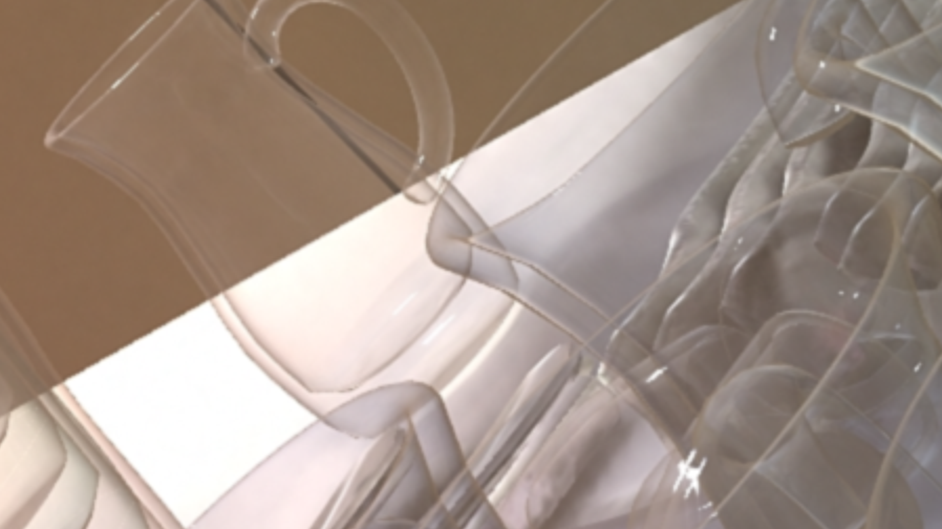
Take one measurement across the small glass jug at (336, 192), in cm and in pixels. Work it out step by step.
True size ≈ 9.4 cm
Opposite edges: (159, 10), (484, 345)
Size in pixels = √((484 − 159)² + (345 − 10)²) = 467 px
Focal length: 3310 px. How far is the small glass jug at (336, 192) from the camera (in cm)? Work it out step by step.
Distance from the camera = focal length × true size / size in pixels = 3310 × 9.4 / 467 = 66.6 cm
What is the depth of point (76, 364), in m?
2.06
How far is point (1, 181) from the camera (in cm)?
206.3
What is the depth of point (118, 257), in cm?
209.4
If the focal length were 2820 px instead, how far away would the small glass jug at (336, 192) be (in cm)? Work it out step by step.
Distance from the camera = focal length × true size / size in pixels = 2820 × 9.4 / 467 = 56.8 cm
